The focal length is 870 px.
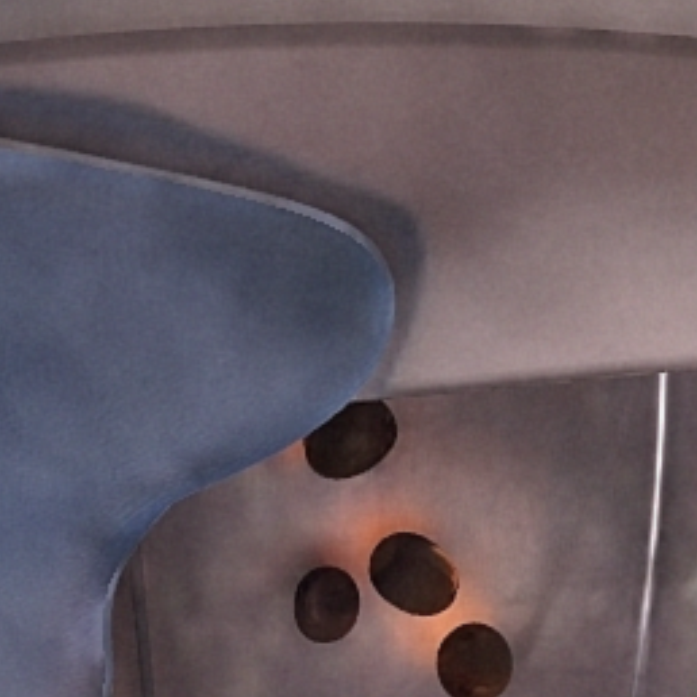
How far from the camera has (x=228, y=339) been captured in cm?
21.8

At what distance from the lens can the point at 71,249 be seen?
204 mm

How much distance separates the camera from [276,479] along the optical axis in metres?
0.469

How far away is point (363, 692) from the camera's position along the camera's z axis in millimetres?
507

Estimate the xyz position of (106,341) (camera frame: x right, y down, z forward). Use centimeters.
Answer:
(-6.0, -0.2, 21.1)

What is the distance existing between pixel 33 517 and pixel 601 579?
418 millimetres

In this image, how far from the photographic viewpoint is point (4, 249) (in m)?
0.200

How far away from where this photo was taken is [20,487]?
21.2 centimetres

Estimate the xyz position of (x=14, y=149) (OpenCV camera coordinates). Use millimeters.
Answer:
(-83, -51, 203)

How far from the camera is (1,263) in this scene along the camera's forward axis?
0.657 feet

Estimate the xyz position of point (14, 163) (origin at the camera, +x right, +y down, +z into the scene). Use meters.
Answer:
(-0.082, -0.047, 0.202)

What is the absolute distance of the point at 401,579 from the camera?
453 mm

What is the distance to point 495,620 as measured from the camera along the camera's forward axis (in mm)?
522
